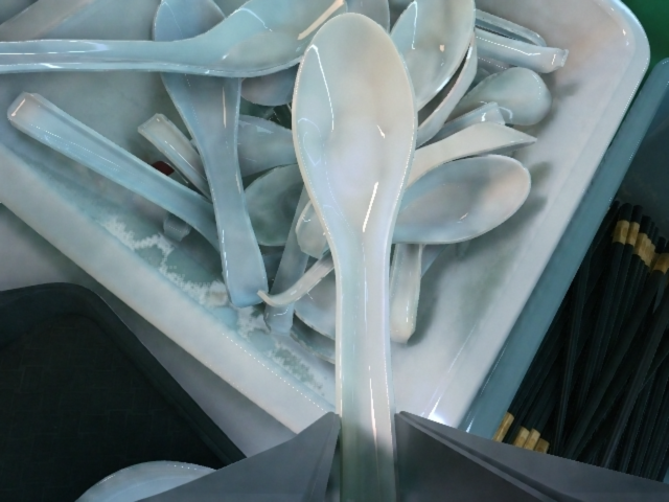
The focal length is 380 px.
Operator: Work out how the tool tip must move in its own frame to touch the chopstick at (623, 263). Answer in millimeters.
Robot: right by 205; down by 50; forward by 186
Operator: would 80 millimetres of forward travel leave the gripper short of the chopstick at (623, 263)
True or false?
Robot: true
